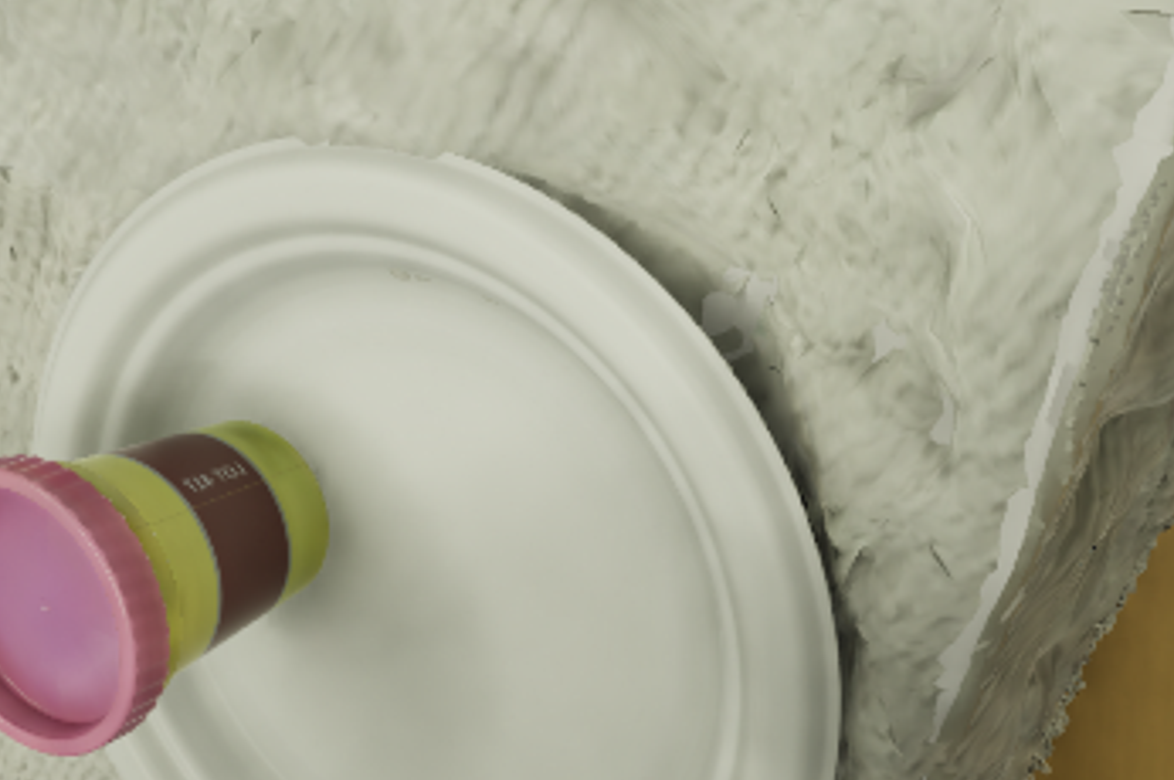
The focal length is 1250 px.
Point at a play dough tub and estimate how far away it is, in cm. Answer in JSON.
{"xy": [222, 571], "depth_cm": 21.5}
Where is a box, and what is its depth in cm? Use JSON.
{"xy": [1148, 181], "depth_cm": 16.5}
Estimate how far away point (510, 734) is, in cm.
23.9
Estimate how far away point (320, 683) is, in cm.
25.7
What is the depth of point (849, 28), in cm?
17.6
